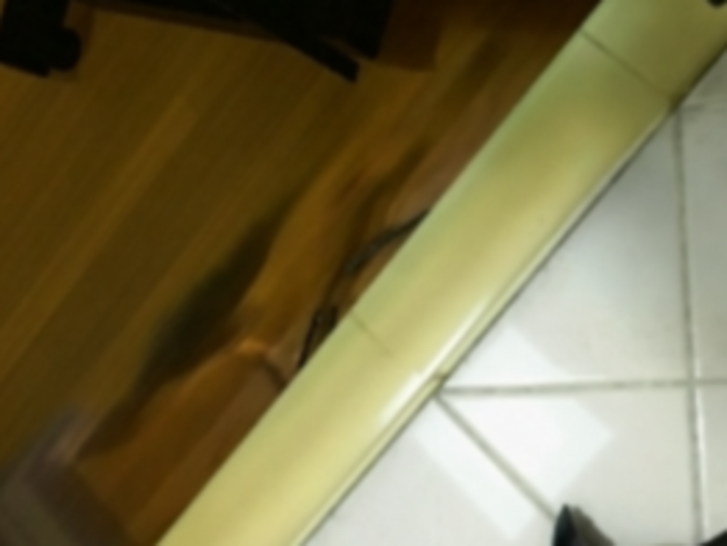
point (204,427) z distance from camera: 1.6 m
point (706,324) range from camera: 0.4 m
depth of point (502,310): 0.4 m
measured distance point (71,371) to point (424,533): 1.4 m
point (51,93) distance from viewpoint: 1.8 m
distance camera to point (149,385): 1.7 m
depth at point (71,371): 1.7 m
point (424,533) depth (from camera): 0.5 m
